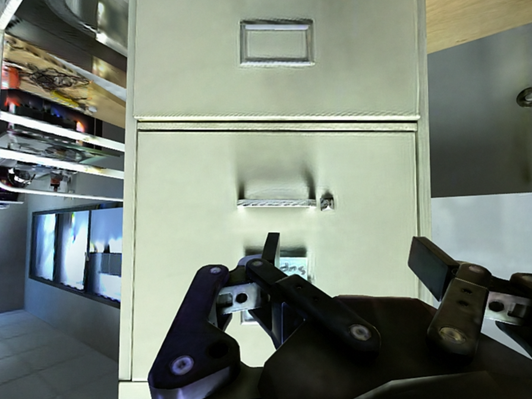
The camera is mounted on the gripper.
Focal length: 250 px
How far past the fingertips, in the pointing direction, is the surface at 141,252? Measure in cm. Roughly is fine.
10 cm more.
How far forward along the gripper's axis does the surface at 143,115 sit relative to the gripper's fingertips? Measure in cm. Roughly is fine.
15 cm.
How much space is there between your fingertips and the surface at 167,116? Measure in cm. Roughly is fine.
Roughly 26 cm.
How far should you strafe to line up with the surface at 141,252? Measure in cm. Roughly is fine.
It comes to 22 cm to the left.
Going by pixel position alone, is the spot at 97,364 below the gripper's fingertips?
Yes.
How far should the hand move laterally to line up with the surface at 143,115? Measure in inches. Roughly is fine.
About 8 in to the left.
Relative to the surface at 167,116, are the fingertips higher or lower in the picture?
In the picture, the fingertips appear lower than the surface at 167,116.
